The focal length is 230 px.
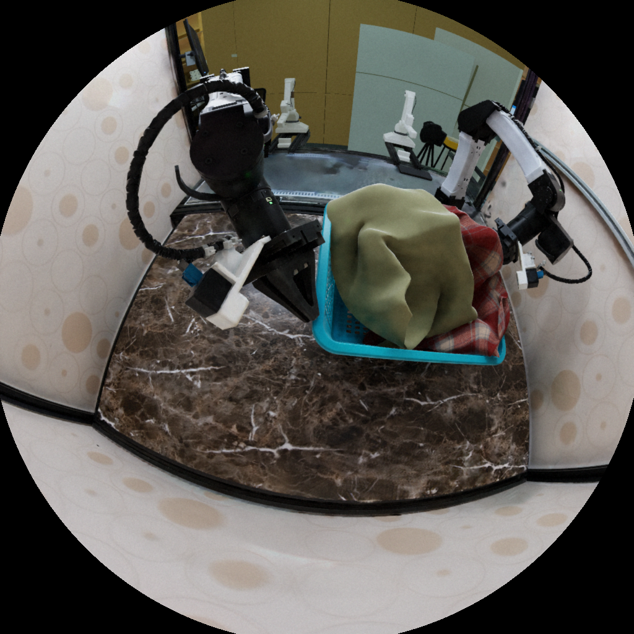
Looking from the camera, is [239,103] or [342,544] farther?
[342,544]

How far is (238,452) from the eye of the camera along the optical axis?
346mm

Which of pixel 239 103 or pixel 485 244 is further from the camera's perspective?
pixel 485 244

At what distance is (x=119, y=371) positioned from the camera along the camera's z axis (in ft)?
1.297

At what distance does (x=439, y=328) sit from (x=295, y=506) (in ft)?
1.366

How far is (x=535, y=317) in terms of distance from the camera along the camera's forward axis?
448 millimetres

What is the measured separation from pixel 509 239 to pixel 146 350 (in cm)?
81.8

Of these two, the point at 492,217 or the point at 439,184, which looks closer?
the point at 492,217

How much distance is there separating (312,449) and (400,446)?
164mm

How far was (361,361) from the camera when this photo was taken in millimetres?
435

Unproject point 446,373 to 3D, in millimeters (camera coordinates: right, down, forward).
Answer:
(281, 123, 422)

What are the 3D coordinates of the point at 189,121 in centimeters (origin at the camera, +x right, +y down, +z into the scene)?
(-48.7, -74.6, 52.5)

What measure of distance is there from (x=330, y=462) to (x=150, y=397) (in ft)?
1.307

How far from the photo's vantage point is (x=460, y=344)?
0.310m

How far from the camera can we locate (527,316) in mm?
481

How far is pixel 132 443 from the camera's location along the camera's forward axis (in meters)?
0.323

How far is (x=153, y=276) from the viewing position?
525 millimetres
